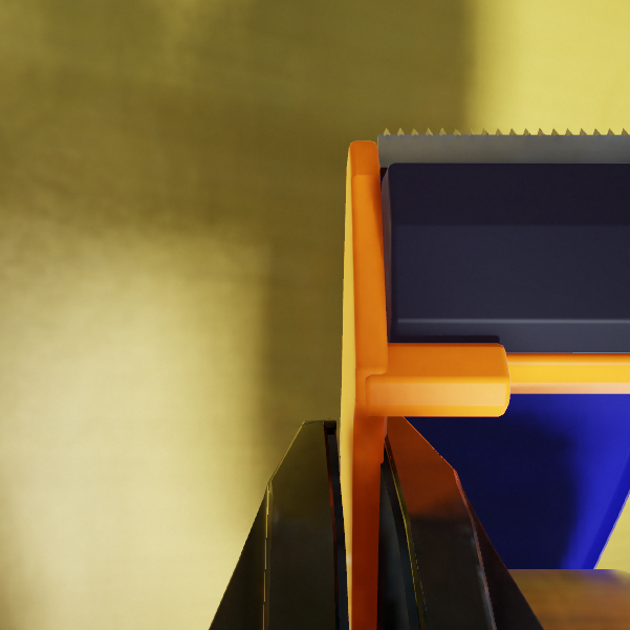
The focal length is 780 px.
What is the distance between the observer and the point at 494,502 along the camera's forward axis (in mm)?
156

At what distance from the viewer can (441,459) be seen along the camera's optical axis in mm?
98

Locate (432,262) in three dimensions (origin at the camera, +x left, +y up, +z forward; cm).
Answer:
(-1.4, 0.6, 9.5)

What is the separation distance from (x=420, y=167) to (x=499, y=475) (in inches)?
2.94

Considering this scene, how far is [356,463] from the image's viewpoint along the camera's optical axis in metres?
0.10

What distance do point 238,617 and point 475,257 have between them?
0.163ft

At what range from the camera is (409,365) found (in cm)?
9.3

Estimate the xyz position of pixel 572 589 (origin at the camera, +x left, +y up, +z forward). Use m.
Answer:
(-0.041, -0.044, 0.125)

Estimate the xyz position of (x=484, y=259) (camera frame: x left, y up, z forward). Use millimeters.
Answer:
(-21, 7, 96)

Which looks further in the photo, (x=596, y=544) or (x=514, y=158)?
(x=596, y=544)

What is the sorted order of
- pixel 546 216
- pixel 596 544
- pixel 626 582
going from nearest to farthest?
pixel 546 216 < pixel 626 582 < pixel 596 544

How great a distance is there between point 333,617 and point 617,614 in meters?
0.06

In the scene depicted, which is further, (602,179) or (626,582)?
(626,582)

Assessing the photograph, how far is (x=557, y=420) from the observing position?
142 mm

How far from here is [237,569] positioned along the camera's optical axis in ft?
0.28

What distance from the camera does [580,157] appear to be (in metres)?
0.11

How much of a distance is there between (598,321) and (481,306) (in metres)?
0.01

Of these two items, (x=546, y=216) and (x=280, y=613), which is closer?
(x=280, y=613)

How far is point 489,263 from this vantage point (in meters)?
0.10

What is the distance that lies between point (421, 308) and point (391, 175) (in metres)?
0.02

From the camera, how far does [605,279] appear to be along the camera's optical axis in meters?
0.10

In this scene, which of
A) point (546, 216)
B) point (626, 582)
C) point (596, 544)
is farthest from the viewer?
point (596, 544)
